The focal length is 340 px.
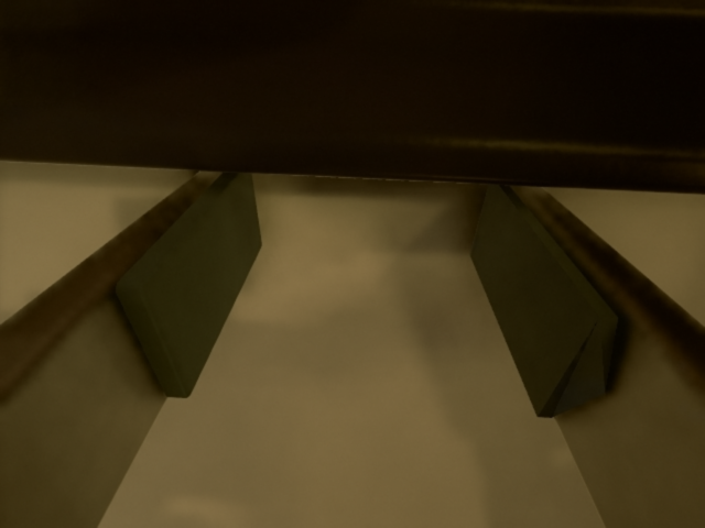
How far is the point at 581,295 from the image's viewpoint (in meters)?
0.041

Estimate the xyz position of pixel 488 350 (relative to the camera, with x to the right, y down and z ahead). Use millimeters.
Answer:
(41, 26, 103)

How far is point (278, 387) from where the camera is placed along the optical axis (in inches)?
4.52

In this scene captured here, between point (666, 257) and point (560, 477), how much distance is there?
0.098 m

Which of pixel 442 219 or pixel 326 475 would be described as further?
pixel 326 475

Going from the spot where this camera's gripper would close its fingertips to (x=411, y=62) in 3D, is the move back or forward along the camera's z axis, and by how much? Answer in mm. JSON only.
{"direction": "back", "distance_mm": 20}

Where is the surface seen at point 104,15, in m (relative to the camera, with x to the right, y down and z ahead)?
(-0.044, -0.044, 0.061)

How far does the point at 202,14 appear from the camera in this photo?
0.061 metres

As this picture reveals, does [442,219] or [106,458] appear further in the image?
[442,219]

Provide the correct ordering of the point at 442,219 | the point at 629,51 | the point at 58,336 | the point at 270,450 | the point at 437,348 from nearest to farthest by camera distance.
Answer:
1. the point at 58,336
2. the point at 629,51
3. the point at 442,219
4. the point at 437,348
5. the point at 270,450

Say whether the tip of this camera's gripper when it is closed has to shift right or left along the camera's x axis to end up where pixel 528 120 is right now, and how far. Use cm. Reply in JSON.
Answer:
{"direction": "right", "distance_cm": 2.4}

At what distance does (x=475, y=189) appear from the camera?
79 mm

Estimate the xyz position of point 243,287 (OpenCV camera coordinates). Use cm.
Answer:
(-3.0, 0.7, 9.5)

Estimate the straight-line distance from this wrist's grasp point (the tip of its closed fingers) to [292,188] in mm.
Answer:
18

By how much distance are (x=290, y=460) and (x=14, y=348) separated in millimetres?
127

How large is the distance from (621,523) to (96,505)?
0.056 meters

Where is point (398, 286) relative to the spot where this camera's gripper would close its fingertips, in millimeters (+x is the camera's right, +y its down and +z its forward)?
(9, 18, 14)

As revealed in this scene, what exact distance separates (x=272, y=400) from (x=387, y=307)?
56mm

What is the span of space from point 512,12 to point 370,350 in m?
0.086

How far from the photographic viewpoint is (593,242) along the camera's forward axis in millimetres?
48

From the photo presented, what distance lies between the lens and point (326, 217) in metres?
0.084

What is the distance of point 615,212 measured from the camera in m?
0.080

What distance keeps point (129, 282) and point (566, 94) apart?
69 millimetres

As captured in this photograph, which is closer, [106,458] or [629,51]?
[106,458]

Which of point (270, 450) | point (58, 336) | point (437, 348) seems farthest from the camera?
point (270, 450)

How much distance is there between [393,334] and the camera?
0.101 m

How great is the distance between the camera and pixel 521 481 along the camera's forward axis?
136 millimetres
